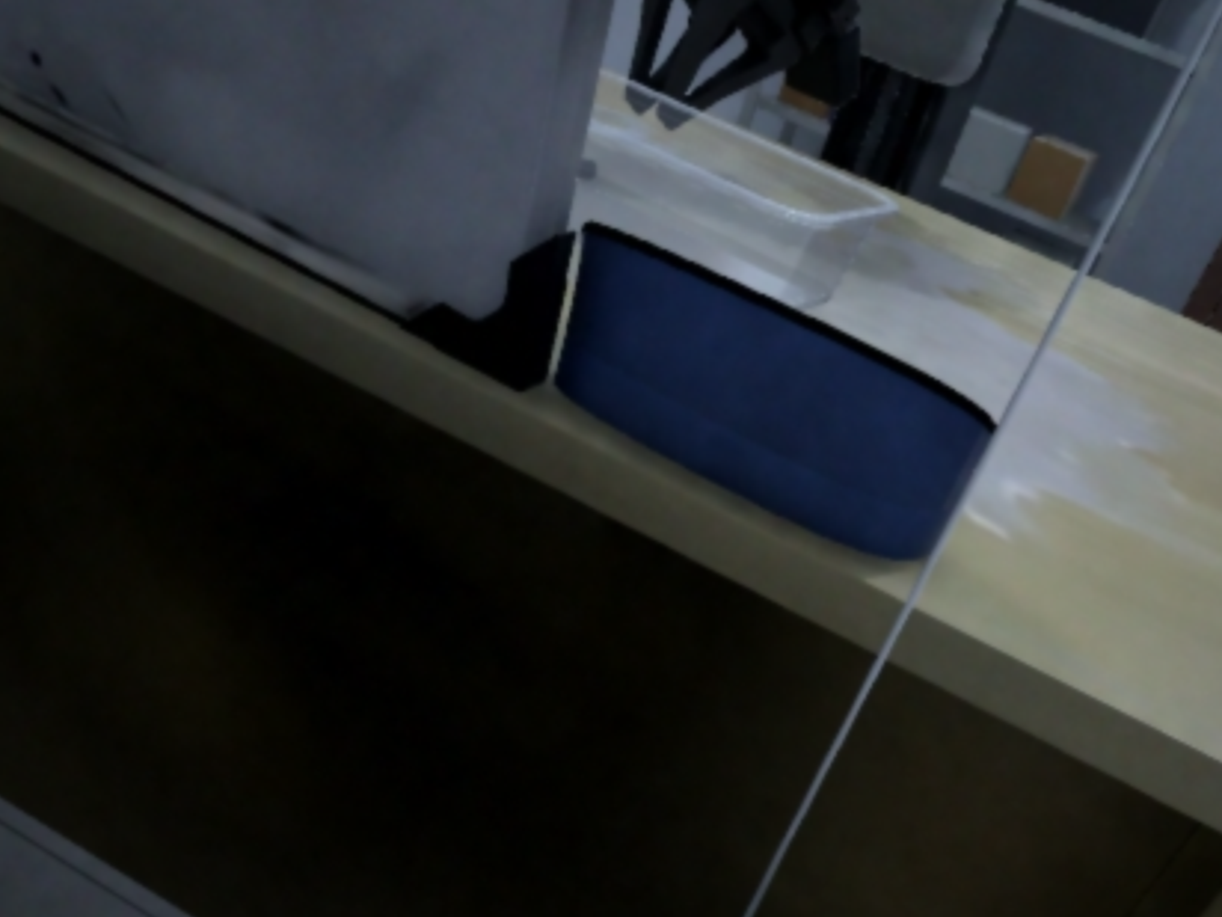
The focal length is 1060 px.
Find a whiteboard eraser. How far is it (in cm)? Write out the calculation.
Location: (722, 416)
Edge pixels: (711, 482), (797, 310)
Span in pixels = √((797 - 711)² + (482 - 310)²) = 192 px
Physical span ≈ 5.2 cm
Depth = focal length · physical span / span in pixels = 1060 · 5.2 / 192 = 28.7 cm
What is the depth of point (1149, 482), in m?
0.419
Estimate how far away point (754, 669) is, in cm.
39.2
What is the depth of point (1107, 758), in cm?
26.7
